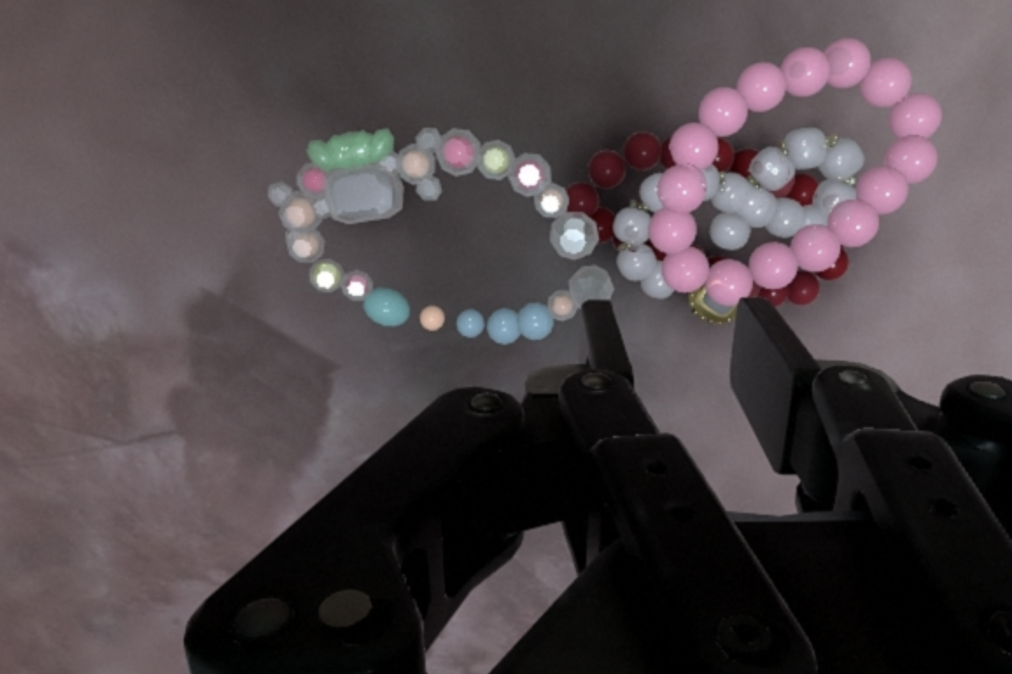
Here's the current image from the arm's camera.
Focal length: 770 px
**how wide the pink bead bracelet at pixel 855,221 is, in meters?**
around 0.05 meters

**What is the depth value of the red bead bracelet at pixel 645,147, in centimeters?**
around 20 centimeters

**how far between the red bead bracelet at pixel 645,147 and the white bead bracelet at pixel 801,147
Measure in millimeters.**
around 39 millimeters

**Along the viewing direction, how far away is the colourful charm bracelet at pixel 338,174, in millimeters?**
around 204 millimeters

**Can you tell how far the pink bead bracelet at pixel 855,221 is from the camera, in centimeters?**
around 19 centimeters

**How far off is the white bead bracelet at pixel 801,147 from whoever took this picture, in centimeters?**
around 19 centimeters

